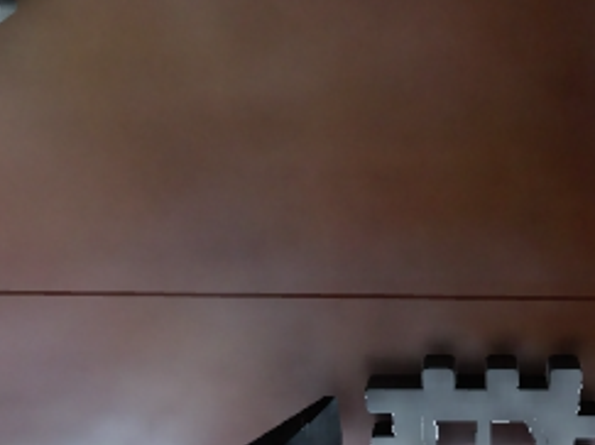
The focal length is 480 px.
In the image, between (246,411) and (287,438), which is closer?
(287,438)

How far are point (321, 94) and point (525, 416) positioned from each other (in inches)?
3.14

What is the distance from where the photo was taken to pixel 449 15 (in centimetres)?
8.0

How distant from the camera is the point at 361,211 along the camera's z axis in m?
0.097

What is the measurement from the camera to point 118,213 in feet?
0.380

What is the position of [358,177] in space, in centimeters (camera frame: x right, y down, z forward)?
(1.3, -0.8, 9.5)

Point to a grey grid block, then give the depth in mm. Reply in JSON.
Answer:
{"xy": [483, 394], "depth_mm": 96}

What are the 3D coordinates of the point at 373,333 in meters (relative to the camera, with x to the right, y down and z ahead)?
(0.017, 0.025, 0.106)

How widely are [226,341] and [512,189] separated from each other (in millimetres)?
72

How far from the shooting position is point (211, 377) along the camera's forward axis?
0.125 meters

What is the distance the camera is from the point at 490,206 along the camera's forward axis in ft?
0.287

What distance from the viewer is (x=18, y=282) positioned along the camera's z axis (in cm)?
13.0

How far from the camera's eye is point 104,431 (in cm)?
14.1

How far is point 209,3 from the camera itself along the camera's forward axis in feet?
0.311

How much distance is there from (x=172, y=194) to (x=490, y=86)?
0.065 metres

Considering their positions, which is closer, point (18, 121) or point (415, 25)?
point (415, 25)

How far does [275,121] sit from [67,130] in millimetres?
39
